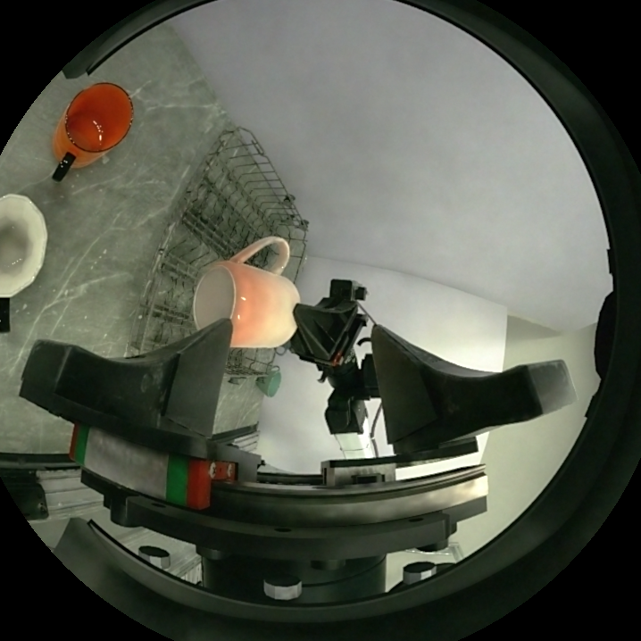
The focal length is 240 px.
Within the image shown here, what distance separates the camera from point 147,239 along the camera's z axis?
312 millimetres

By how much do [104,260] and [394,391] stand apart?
1.278 feet

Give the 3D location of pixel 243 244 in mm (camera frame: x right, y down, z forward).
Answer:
(-192, -190, 568)

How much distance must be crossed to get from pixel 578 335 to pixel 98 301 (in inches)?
65.03

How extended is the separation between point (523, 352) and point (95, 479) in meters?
1.19

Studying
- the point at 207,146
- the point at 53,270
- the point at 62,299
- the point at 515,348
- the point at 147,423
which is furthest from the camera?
the point at 515,348

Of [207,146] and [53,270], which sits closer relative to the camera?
[53,270]

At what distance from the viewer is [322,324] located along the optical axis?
0.31 meters

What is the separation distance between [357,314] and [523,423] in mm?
981

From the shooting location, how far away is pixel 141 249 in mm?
306

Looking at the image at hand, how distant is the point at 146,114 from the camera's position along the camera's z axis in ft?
0.69

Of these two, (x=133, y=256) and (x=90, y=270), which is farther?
(x=133, y=256)

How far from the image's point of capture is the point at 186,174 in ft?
1.12

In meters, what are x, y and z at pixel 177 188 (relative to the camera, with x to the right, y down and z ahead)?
(-0.252, -0.231, 0.335)

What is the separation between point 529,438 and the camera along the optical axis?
68.1 centimetres

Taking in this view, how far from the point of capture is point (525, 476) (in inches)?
25.02

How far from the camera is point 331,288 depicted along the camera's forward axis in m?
0.40
